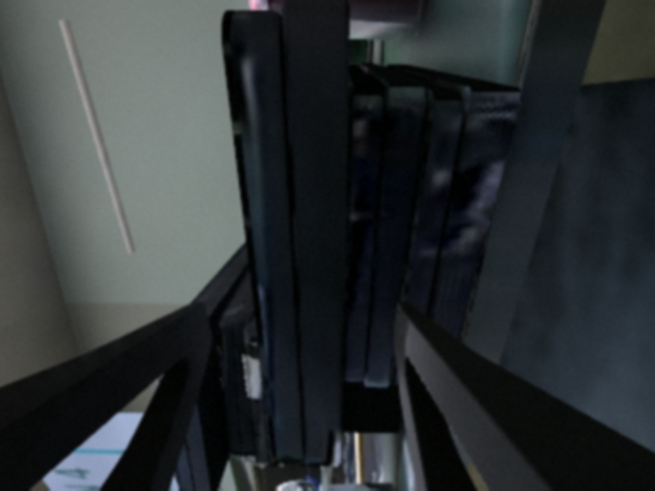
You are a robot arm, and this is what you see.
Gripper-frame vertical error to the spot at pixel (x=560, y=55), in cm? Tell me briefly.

Move 6.7 cm up.

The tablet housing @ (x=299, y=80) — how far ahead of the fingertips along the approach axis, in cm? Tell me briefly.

It's 0.8 cm.

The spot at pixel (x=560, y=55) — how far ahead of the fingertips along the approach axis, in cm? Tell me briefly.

It's 5.2 cm.

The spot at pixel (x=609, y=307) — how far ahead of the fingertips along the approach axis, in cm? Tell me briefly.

It's 12.3 cm.

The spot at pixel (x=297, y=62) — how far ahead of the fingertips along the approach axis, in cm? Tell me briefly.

It's 0.8 cm.

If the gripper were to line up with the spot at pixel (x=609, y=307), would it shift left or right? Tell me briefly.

Right for the spot at pixel (x=609, y=307).

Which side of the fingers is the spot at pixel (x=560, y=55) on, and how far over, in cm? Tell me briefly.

8.3 cm to the right, more or less.

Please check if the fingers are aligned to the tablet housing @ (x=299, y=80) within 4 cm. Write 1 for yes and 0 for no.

0

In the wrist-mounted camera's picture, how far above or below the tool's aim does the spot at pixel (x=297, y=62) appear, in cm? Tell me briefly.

The spot at pixel (x=297, y=62) is 6.4 cm up.

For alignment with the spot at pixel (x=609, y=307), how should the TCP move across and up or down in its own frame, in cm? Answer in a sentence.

It's 21.2 cm to the right and 9.3 cm down in the gripper's frame.

